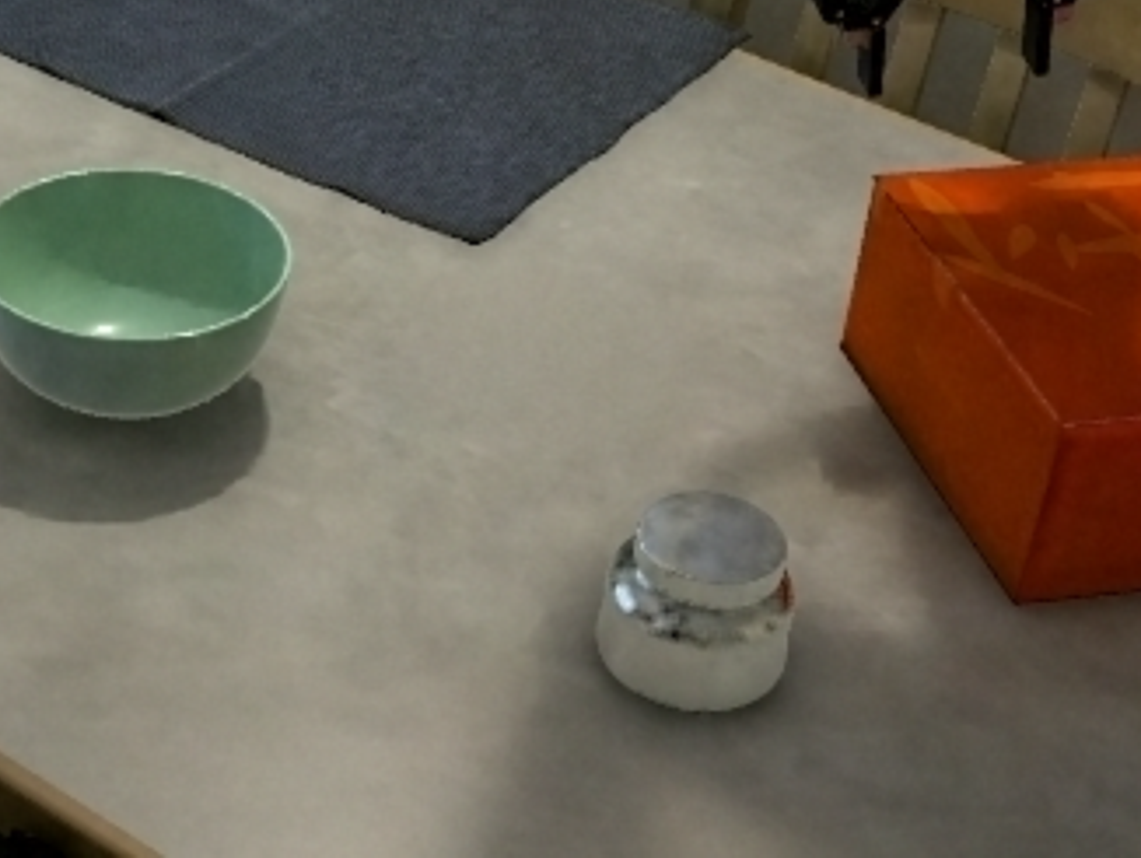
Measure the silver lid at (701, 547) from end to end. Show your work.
Real span ≈ 6.2 cm
Opposite edges: (637, 535), (783, 564)
Span in pixels = √((783 - 637)² + (564 - 535)²) = 149 px
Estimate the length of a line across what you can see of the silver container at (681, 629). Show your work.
Real span ≈ 8.1 cm
Opposite edges: (599, 610), (786, 654)
Span in pixels = √((786 - 599)² + (654 - 610)²) = 192 px
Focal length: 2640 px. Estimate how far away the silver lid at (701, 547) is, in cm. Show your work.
Distance from the camera = focal length · real span / span in pixels = 2640 · 6.2 / 149 = 109.9 cm
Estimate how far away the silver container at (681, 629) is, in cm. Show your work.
Distance from the camera = focal length · real span / span in pixels = 2640 · 8.1 / 192 = 111.4 cm
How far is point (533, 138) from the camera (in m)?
1.507
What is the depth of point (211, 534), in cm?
117.8
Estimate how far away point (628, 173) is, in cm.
149.0
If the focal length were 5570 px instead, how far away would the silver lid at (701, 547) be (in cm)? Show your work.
Distance from the camera = focal length · real span / span in pixels = 5570 · 6.2 / 149 = 231.8 cm
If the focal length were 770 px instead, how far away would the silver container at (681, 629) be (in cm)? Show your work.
Distance from the camera = focal length · real span / span in pixels = 770 · 8.1 / 192 = 32.5 cm
